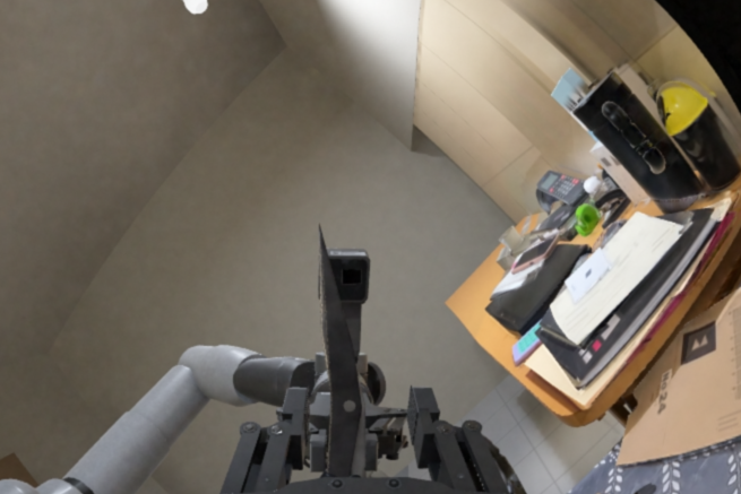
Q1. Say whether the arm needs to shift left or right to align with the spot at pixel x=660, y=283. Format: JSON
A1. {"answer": "right"}

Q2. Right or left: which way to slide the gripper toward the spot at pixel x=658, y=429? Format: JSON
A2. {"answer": "right"}

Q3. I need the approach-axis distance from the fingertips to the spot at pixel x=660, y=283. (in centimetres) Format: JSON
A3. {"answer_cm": 24.7}

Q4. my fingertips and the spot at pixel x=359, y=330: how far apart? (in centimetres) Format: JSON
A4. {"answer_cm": 21.2}

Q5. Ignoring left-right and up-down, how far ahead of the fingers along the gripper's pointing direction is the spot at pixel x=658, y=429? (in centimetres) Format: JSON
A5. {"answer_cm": 12.8}

